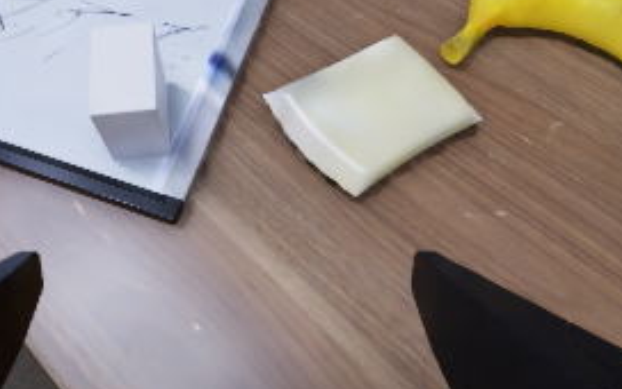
Going straight from the block located at (136, 120) to the pale yellow sponge located at (362, 106) covers 132 millimeters.
The spot at pixel (284, 113) and the spot at pixel (78, 46) sit about 140 millimeters from each other.
Depth comparison of the pale yellow sponge located at (362, 106) and the block located at (136, 120): the farther is the pale yellow sponge.
The camera's distance to the spot at pixel (284, 113) is greater than its distance to the spot at pixel (424, 266) by 168 millimeters.
The depth of the spot at pixel (97, 110) minus the depth of the spot at pixel (600, 348) comes out to 129 millimeters.
